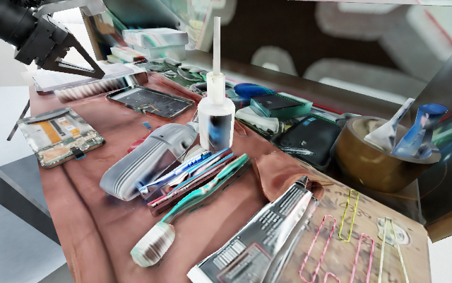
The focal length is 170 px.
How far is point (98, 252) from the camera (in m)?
0.146
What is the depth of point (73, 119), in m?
0.289
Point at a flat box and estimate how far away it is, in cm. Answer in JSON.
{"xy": [297, 105], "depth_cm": 34.8}
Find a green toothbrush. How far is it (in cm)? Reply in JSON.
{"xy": [159, 231], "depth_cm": 14.7}
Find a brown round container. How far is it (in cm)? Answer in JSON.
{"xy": [397, 171], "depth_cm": 19.4}
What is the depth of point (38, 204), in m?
0.553
